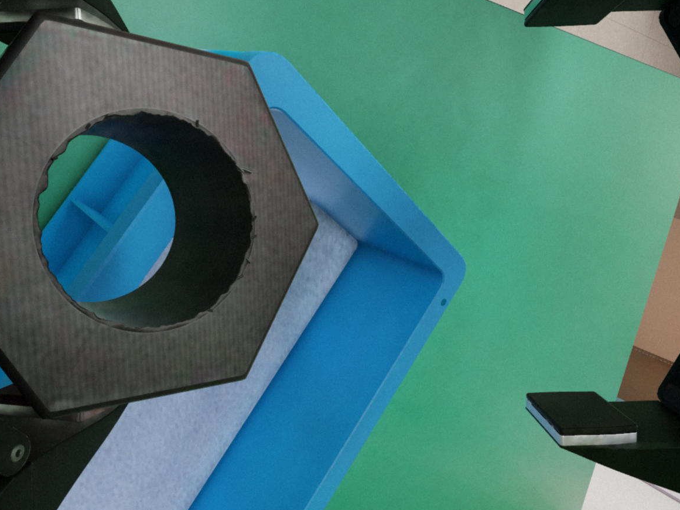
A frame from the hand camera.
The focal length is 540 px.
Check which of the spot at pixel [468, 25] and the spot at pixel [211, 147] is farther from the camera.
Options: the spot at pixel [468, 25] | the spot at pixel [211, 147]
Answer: the spot at pixel [468, 25]
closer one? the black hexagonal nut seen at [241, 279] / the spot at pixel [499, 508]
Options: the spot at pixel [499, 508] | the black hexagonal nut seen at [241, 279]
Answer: the black hexagonal nut seen at [241, 279]
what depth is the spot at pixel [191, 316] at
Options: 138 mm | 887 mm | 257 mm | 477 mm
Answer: 138 mm
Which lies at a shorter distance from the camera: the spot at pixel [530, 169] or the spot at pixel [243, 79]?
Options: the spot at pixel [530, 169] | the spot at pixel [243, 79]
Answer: the spot at pixel [243, 79]
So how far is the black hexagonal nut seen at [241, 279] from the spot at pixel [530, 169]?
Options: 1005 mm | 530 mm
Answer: 530 mm
